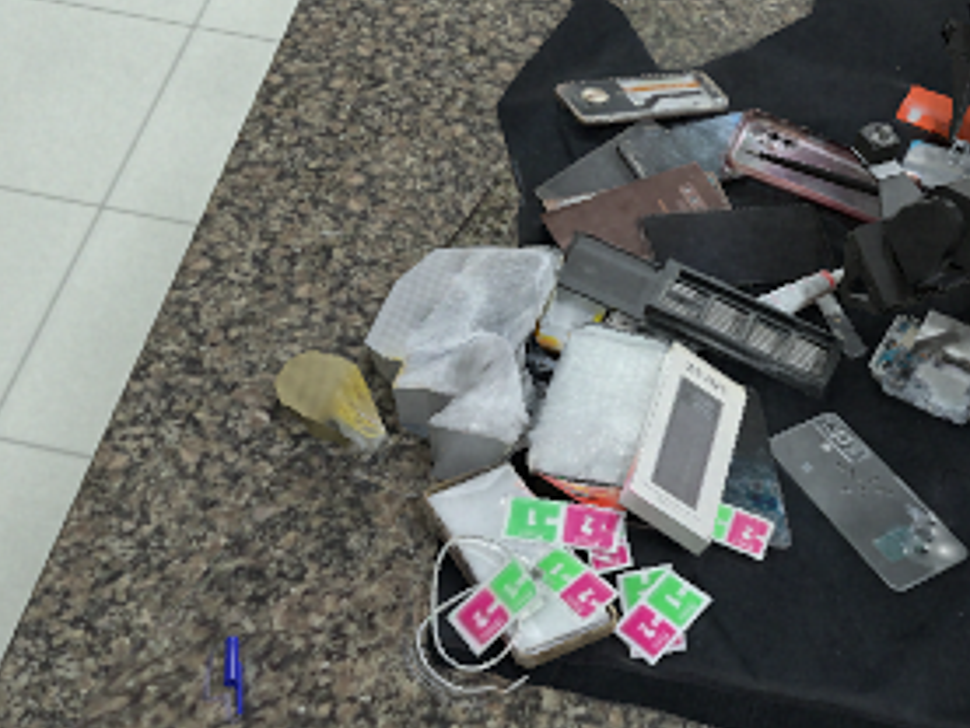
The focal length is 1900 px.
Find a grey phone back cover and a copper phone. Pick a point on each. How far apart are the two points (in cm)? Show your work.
Grey phone back cover: at (922, 544), depth ≈ 141.1 cm
Copper phone: at (607, 218), depth ≈ 161.5 cm
Offset in the image plane ≈ 32.8 cm
Depth offset = 161.5 - 141.1 = 20.4 cm
Total distance = sqrt(offset in the image plane^2 + depth offset^2) = sqrt(32.8^2 + 20.4^2) = 38.6 cm
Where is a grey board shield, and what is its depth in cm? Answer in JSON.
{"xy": [964, 355], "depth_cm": 154.7}
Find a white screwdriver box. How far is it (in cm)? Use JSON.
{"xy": [681, 481], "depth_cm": 138.3}
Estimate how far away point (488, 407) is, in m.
1.409
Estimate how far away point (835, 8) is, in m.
1.911
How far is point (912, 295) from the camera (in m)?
1.450
